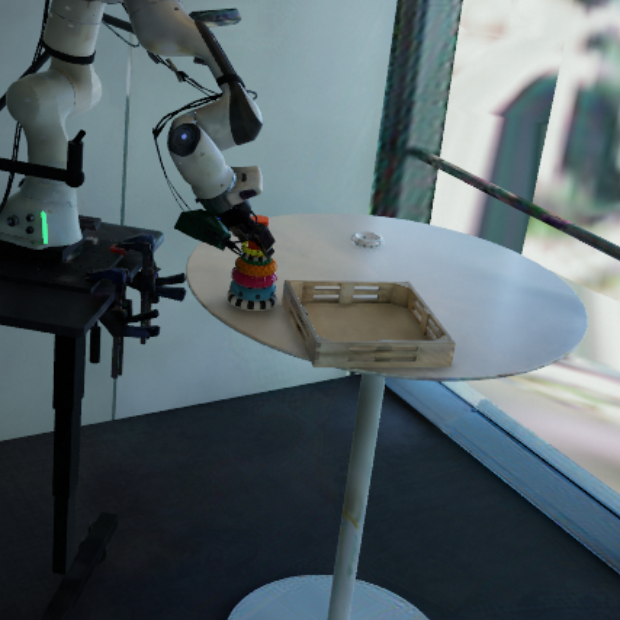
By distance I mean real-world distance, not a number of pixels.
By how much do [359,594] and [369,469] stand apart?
614mm

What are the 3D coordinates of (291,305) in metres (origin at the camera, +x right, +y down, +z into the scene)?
(-0.039, -0.009, 2.376)

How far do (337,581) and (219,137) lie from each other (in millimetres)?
1288

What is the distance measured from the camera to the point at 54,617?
2818mm

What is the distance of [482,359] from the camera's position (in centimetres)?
231.6

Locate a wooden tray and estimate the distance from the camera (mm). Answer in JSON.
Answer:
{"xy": [392, 334], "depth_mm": 2365}

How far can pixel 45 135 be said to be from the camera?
247.9 cm

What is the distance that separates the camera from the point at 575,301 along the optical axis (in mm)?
2654

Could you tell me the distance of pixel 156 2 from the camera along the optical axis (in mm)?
2209

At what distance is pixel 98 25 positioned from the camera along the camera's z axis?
95.32 inches

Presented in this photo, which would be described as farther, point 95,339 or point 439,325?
point 95,339

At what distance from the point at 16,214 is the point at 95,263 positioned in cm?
20.8

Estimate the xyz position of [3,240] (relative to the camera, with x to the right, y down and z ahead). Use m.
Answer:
(-0.693, -0.158, 2.587)

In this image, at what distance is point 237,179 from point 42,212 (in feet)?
1.85

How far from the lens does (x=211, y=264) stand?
260.6 centimetres

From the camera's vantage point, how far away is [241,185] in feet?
7.26

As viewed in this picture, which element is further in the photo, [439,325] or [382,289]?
[382,289]
